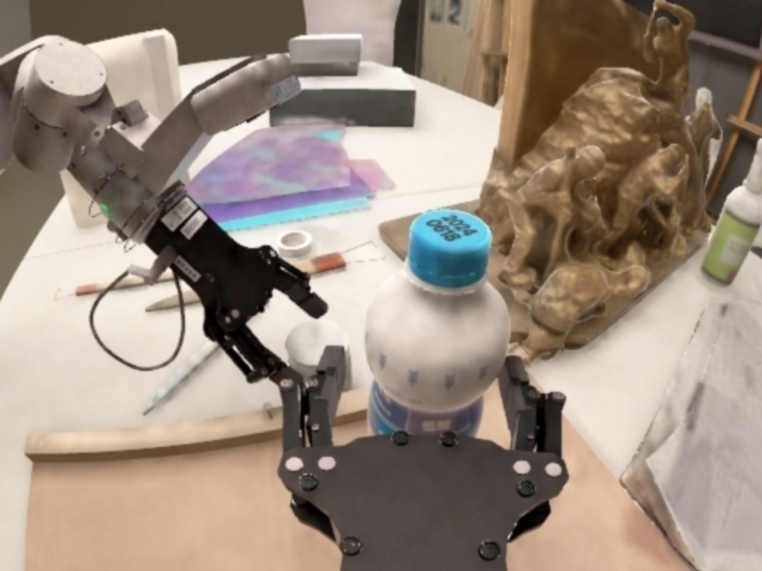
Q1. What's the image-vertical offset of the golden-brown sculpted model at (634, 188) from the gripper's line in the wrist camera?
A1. Up 1.9 cm.

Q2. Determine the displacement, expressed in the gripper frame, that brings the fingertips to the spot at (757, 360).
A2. Right 38.5 cm, down 13.0 cm and forward 10.9 cm.

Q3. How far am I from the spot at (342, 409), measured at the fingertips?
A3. 13.9 cm.

